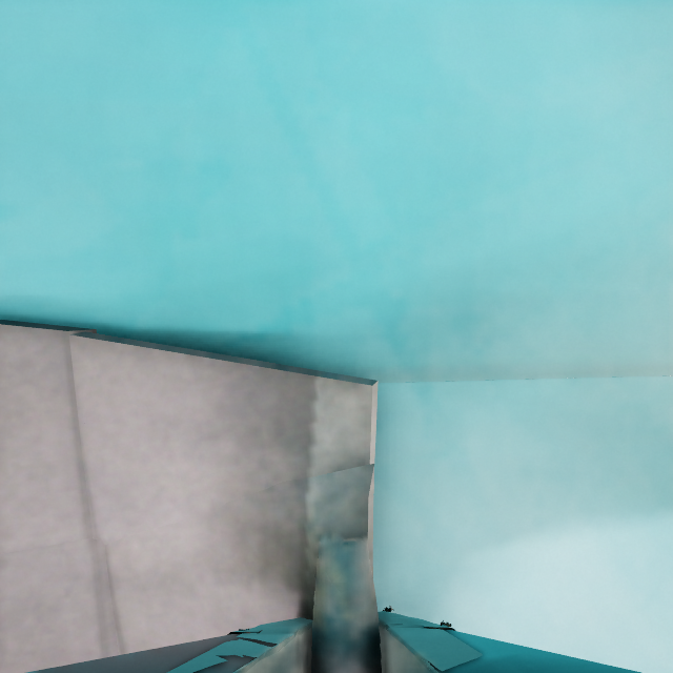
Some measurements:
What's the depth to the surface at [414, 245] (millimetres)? Close to 150 millimetres.
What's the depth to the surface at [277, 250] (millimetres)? Close to 143 millimetres.
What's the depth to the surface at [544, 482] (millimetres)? Close to 154 millimetres.
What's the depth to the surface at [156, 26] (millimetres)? Close to 139 millimetres.
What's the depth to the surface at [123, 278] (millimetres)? Close to 135 millimetres.
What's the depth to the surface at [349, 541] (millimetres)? Close to 110 millimetres.
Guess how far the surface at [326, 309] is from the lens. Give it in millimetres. Around 144 millimetres.
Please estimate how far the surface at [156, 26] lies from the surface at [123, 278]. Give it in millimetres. Roughly 67 millimetres in a straight line.
